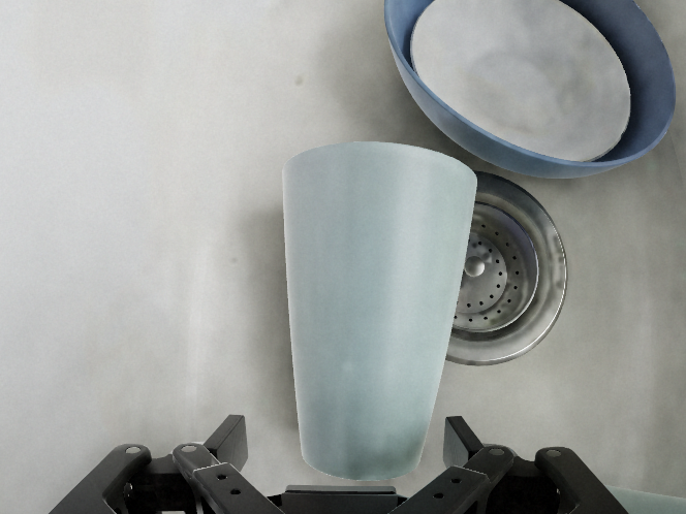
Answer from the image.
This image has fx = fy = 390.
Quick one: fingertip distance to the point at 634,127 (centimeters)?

23.4 centimeters

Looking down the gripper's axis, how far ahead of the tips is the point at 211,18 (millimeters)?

49 millimeters

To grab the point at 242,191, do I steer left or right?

left

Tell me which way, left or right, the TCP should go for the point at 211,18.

left

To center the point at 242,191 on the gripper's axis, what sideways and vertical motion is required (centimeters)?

left by 6.2 centimeters; up by 11.9 centimeters

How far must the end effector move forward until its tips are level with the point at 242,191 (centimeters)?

5.2 centimeters

